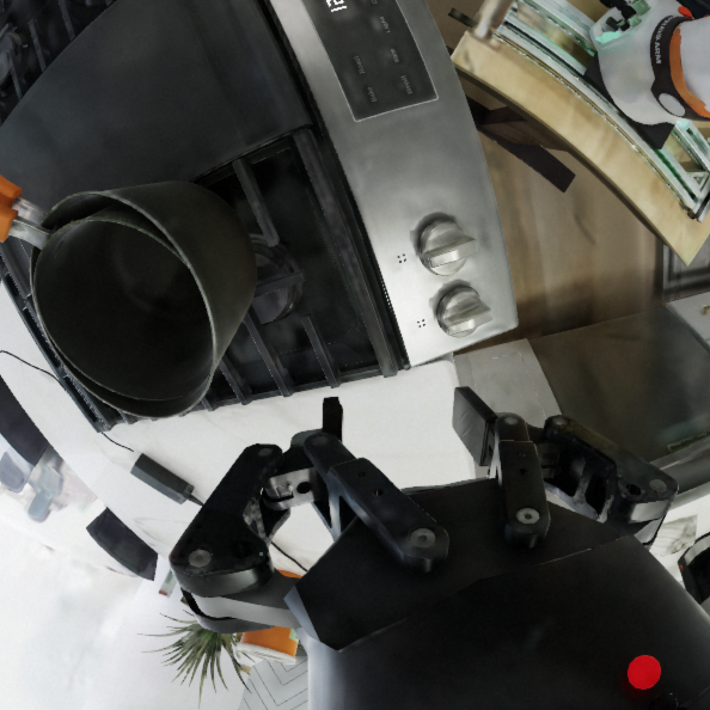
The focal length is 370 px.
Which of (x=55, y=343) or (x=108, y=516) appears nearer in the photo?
(x=55, y=343)

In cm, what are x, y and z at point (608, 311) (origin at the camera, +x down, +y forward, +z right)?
(-17.0, 124.5, 103.7)

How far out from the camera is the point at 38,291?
21.1cm

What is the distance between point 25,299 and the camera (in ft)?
1.279

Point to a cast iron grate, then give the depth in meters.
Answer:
(383,348), 0.365 meters

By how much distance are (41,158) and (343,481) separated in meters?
0.488

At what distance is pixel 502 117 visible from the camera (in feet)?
2.190

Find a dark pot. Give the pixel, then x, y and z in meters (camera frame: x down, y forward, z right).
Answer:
(189, 215), at (-0.096, 0.222, -0.113)

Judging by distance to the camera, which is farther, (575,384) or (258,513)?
(575,384)

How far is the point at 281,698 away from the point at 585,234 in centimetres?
199.3

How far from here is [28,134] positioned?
257mm

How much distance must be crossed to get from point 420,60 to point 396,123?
0.225 feet

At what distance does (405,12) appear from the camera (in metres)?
0.225

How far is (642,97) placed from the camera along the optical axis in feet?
0.884

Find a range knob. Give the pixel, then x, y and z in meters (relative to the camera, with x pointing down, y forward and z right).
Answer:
(442,259), at (-0.081, 0.304, 0.077)

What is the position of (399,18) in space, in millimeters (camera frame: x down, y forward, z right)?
(-297, 228, 47)

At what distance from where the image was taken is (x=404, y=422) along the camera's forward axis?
0.456 meters

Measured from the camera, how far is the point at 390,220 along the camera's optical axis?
1.051 ft

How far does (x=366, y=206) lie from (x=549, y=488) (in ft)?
0.892
